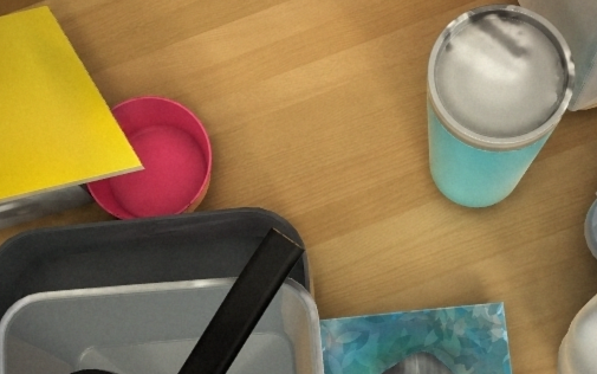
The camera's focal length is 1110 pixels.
Tell me the distance from the viewpoint to the teal tumbler at <473, 122>. Use m.
0.62 m.
Of the yellow slab at <7, 84> and the surface at <553, 68>, which has the smaller depth?
The surface at <553, 68>.
What's the spatial distance between the yellow slab at <7, 84> and the teal tumbler at <473, 122>? Use m.
0.32 m.
Depth to the surface at <317, 281>, please. Use m.
0.79 m.
Kindly provide the distance between the surface at <18, 117> and the surface at <260, 165>. Use m.
0.18 m.
Has the surface at <18, 117> got more than 0.36 m of space between it and the camera? (Y/N)
Y.
Quick one: depth of the surface at <413, 44>? Use m.
0.83 m.
What distance separates the surface at <377, 321> from the camera? Use m.
0.73 m.
